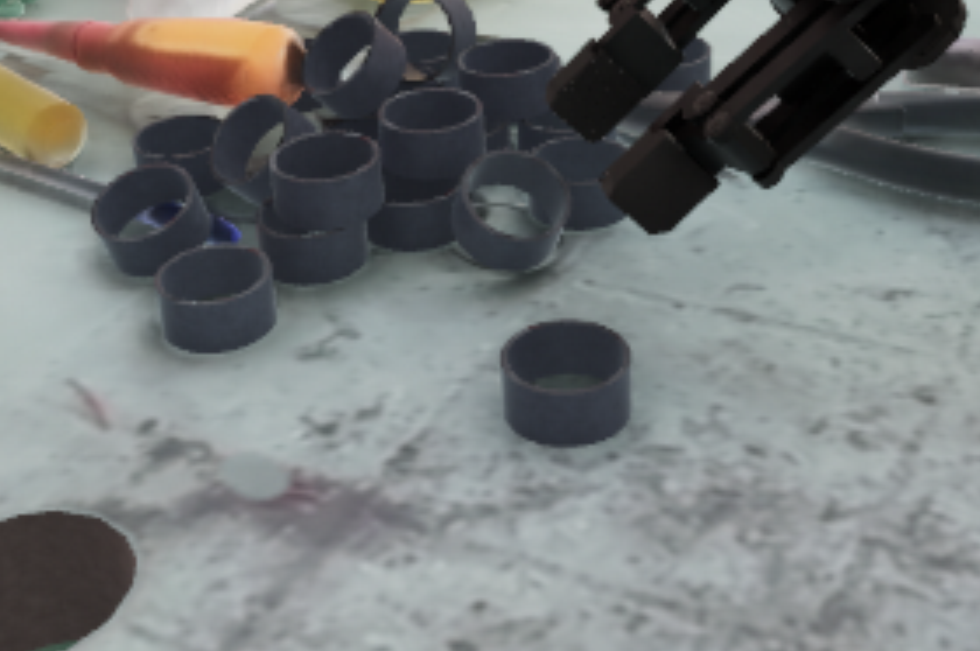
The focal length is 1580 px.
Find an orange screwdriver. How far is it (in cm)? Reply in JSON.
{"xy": [260, 50], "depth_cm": 46.8}
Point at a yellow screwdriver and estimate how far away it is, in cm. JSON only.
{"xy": [36, 113], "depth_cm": 47.8}
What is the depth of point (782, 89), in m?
0.327
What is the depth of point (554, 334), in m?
0.367
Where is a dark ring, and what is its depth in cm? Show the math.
Pixel: (117, 197)
Edges: (103, 244), (199, 189)
Apparent size = √((199 - 103)² + (244 - 189)²) = 111 px
Actual size ≈ 2.9 cm
Distance = focal length × actual size / apparent size = 1580 × 2.9 / 111 = 41.3 cm
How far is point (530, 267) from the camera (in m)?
0.415
